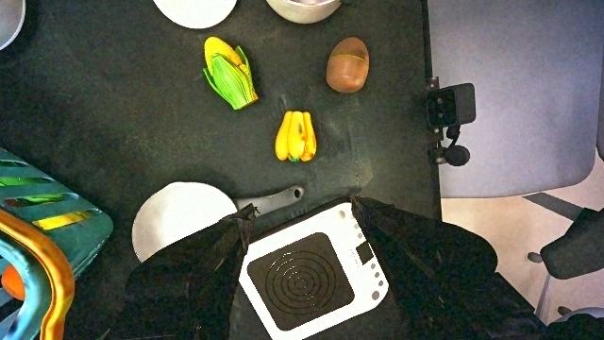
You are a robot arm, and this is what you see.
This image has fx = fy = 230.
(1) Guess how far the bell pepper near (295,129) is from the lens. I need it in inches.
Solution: Its depth is about 10.0 inches.
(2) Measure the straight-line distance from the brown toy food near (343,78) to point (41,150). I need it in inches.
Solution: The distance is about 14.8 inches.
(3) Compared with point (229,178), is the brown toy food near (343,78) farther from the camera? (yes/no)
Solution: No
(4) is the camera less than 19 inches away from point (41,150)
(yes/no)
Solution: Yes
